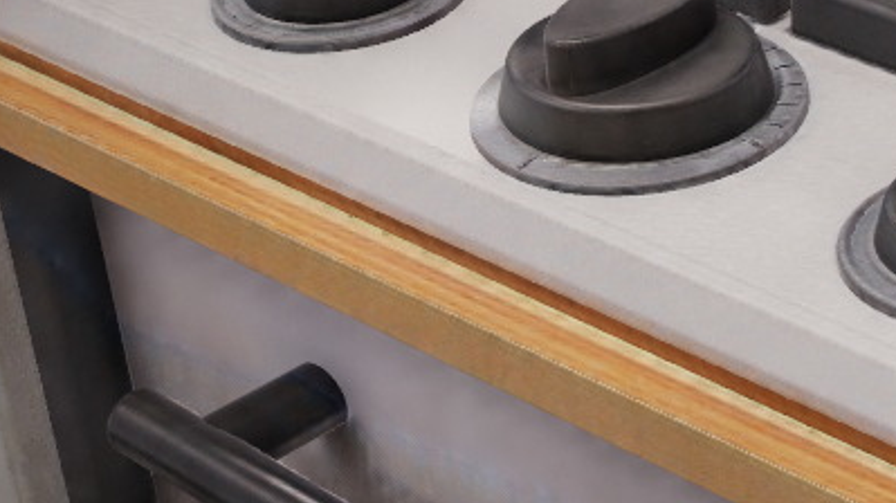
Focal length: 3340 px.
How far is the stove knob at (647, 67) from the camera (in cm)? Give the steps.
Physical span ≈ 4.6 cm
Endpoints: (514, 135), (743, 20)
Span in pixels = √((743 − 514)² + (135 − 20)²) = 256 px
Depth = focal length × physical span / span in pixels = 3340 × 4.6 / 256 = 60.0 cm
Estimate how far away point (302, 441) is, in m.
0.643
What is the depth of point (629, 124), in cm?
55.9
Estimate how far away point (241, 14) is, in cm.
62.0
